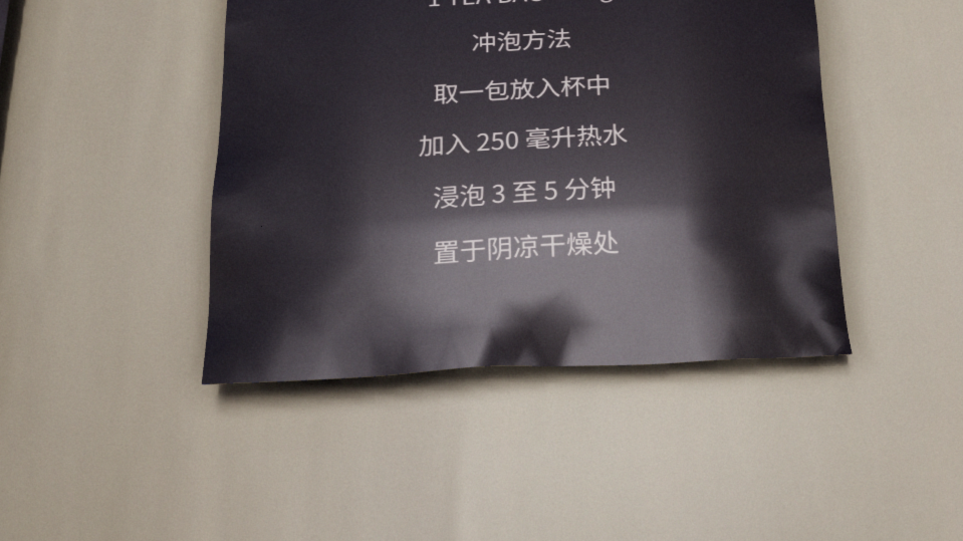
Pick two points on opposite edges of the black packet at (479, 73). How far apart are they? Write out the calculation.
Physical span: about 8.1 cm
Endpoints: (221, 87), (819, 56)
Span in pixels = sqrt((819 - 221)^2 + (87 - 56)^2) = 599 px
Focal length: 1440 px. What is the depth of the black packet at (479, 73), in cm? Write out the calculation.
Distance = focal length * physical span / span in pixels = 1440 * 8.1 / 599 = 19.5 cm
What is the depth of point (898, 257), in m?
0.189
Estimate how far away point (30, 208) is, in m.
0.194
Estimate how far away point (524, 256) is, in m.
0.182
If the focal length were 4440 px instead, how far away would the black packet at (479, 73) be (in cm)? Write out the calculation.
Distance = focal length * physical span / span in pixels = 4440 * 8.1 / 599 = 60.0 cm
